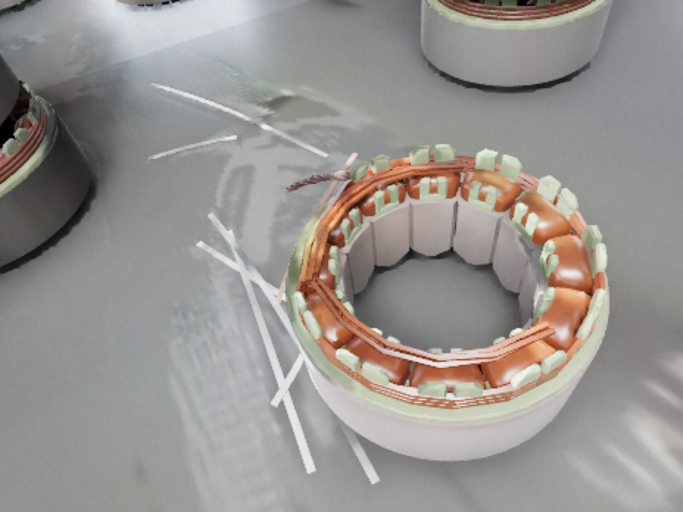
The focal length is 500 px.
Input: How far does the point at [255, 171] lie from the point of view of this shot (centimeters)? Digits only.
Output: 31.0
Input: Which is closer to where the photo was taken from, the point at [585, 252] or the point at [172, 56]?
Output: point at [585, 252]
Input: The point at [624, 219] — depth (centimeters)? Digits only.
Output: 25.5
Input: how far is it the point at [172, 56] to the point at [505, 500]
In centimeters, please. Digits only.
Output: 39.9
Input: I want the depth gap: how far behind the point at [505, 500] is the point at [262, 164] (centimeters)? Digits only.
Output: 13.2
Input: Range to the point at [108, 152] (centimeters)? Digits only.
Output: 34.1
